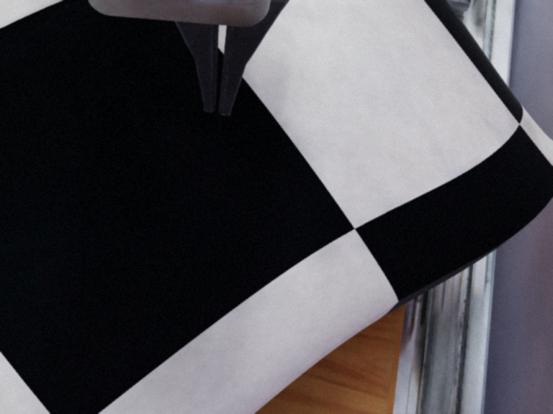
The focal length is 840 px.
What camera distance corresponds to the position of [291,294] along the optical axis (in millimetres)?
348

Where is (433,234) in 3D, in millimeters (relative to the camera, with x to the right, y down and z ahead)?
(71, 13, 384)

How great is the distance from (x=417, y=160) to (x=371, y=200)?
0.035m

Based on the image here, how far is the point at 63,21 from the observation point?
0.368 meters

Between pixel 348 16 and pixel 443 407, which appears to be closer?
pixel 348 16

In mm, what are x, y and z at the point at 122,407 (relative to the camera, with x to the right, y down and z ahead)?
(-58, 76, 317)

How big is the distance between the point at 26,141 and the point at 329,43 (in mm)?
147

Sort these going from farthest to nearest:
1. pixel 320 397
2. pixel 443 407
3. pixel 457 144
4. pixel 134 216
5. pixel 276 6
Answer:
pixel 443 407
pixel 320 397
pixel 457 144
pixel 134 216
pixel 276 6

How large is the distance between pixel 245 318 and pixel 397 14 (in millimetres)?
188

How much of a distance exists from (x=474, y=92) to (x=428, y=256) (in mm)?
105

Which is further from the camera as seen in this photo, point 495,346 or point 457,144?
point 495,346

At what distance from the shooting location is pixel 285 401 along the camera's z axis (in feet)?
1.653

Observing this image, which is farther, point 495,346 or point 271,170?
point 495,346

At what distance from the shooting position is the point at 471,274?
0.588m

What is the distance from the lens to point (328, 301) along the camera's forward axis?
357 mm

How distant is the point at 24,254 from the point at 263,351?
0.102 meters

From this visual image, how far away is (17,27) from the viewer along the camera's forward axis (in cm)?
36.6

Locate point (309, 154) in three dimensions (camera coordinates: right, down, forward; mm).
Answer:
(14, -23, 366)

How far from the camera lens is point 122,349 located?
1.044 ft

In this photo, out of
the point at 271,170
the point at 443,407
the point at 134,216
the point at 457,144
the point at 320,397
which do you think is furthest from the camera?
the point at 443,407

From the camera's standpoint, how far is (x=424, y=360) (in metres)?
0.563

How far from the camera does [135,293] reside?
0.323 meters

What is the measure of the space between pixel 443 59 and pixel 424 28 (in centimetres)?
2.0
